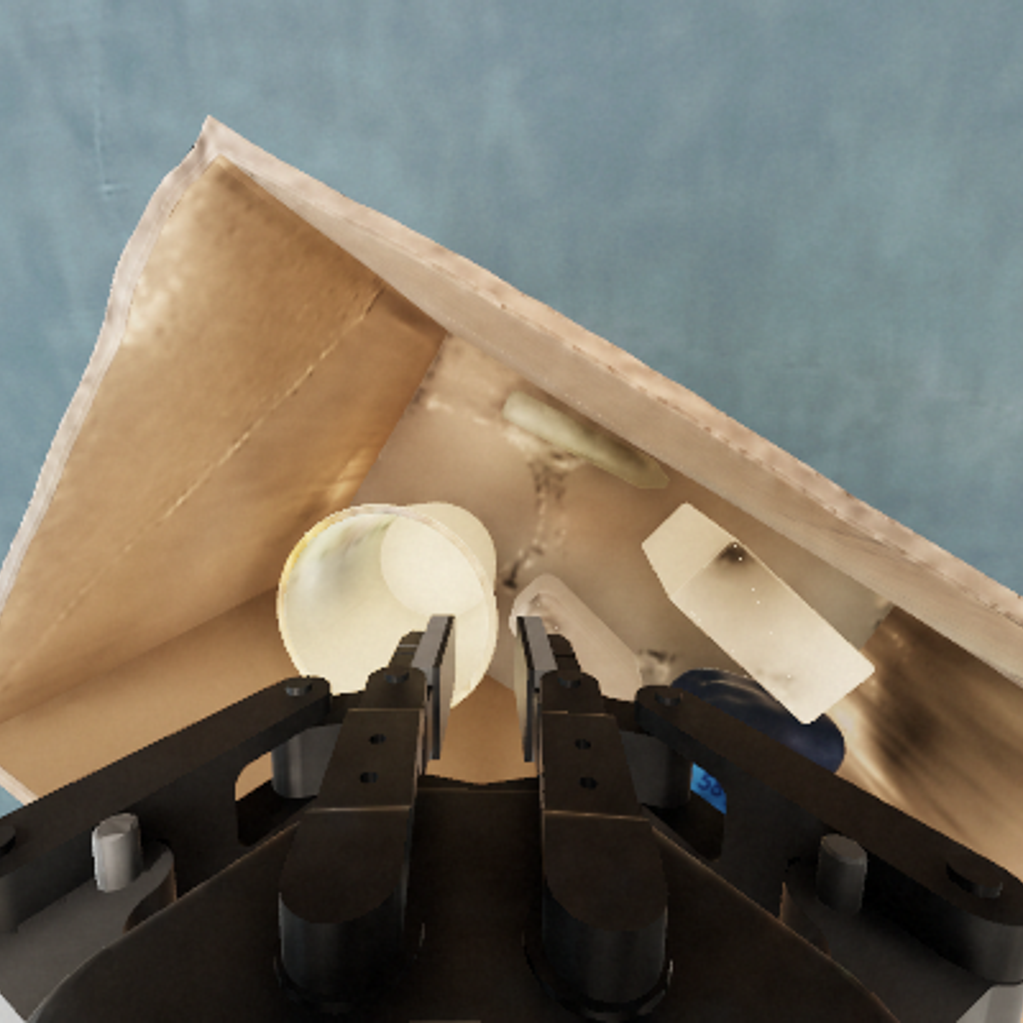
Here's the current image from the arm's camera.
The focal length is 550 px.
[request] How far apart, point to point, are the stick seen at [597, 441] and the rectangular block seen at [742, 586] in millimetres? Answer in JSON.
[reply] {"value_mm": 83}
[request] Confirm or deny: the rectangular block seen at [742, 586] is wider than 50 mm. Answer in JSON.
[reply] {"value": false}
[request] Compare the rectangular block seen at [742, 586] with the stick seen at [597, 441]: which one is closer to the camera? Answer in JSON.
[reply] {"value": "rectangular block"}
